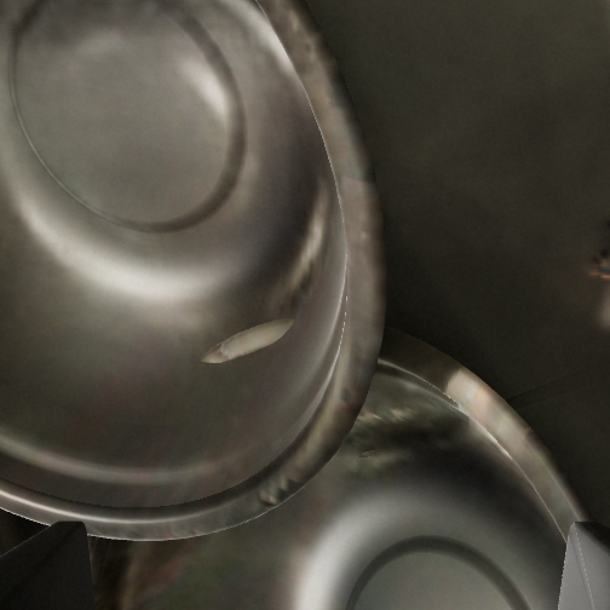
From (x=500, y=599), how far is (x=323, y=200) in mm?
99

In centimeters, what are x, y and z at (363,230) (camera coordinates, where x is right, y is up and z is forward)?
(0.8, 1.0, 12.0)

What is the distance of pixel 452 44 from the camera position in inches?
6.22

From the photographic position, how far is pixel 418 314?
19.2 cm

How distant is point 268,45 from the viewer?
168 millimetres

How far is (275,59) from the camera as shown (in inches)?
6.67

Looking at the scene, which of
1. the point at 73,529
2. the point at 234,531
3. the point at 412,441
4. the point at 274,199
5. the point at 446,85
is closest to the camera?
the point at 73,529

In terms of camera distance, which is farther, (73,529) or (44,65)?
(44,65)

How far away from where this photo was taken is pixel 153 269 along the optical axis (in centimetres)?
21.1

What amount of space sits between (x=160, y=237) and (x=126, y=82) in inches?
1.54

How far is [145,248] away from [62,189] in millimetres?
25

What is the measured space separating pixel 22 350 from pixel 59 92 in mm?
64

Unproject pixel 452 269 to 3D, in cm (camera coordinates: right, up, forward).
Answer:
(3.2, 0.8, 18.3)

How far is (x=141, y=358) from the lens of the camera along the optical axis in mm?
209

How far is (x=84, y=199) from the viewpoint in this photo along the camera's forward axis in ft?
0.676

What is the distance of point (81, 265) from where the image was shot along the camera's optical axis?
0.712 ft

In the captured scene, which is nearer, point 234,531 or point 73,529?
point 73,529

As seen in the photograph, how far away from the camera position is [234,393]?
0.615 ft

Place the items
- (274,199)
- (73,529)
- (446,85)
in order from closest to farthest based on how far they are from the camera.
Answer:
1. (73,529)
2. (446,85)
3. (274,199)

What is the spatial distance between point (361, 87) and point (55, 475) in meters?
0.109

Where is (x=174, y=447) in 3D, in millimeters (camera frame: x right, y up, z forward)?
(-28, -31, 187)

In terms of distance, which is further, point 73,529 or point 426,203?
point 426,203

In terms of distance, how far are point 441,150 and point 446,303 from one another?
0.117ft
